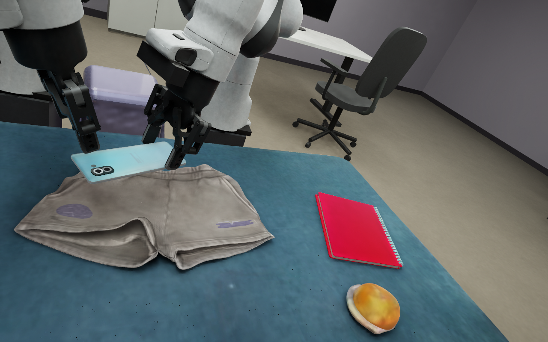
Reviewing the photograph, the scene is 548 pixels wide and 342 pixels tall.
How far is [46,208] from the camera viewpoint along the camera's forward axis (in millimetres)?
526

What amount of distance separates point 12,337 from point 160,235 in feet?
0.728

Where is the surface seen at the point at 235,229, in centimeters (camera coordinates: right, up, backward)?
(-7.4, -11.3, -63.7)

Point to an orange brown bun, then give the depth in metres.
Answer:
[378,319], 0.548 metres

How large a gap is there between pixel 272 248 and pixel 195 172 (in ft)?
0.764

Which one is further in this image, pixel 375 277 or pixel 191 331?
pixel 375 277

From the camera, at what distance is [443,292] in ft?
2.321

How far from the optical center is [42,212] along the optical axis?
51.8 cm

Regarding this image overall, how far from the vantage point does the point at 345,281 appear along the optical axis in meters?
0.636

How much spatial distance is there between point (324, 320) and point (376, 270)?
0.200 metres

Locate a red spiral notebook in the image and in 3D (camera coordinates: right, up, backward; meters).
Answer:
[349, 225], at (0.176, -0.127, -0.772)

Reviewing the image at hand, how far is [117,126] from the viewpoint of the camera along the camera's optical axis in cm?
91.5

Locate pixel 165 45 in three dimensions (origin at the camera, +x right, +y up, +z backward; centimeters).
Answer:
(-14.4, 16.8, -44.0)

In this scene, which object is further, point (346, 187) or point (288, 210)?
point (346, 187)

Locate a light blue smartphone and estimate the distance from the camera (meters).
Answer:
(143,160), 0.544 meters

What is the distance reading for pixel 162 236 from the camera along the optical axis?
1.822 ft

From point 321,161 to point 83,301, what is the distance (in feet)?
2.404

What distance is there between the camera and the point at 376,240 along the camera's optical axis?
0.758 m

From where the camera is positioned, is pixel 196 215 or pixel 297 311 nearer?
pixel 297 311

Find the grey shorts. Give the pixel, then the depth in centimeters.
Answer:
(189, 226), 60.2 centimeters

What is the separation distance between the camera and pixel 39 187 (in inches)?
22.48
